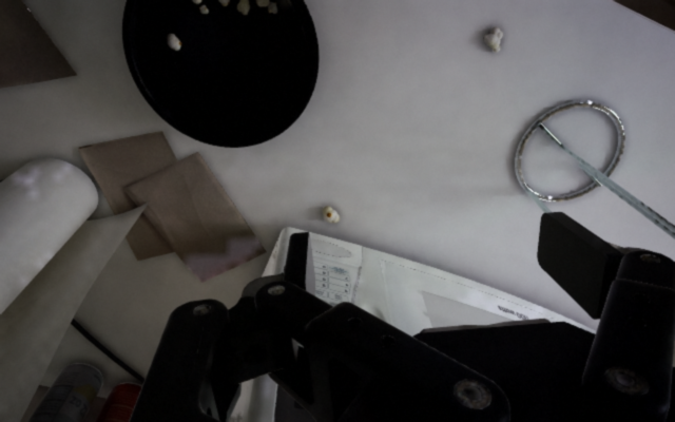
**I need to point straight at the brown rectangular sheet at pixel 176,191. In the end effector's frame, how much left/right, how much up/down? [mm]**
218 mm to the left; 94 mm down

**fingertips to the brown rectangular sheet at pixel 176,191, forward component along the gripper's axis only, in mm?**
343 mm

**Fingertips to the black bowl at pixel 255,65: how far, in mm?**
343 mm

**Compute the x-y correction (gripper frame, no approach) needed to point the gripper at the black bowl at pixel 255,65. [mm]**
108 mm to the left; 53 mm up

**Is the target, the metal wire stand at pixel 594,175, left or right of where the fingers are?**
Right

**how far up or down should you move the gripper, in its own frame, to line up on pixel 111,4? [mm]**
111 mm up

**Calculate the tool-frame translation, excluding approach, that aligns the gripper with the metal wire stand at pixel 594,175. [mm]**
273 mm to the right; 65 mm down

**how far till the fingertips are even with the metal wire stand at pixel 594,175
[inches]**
11.6 in

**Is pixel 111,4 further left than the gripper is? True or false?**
True

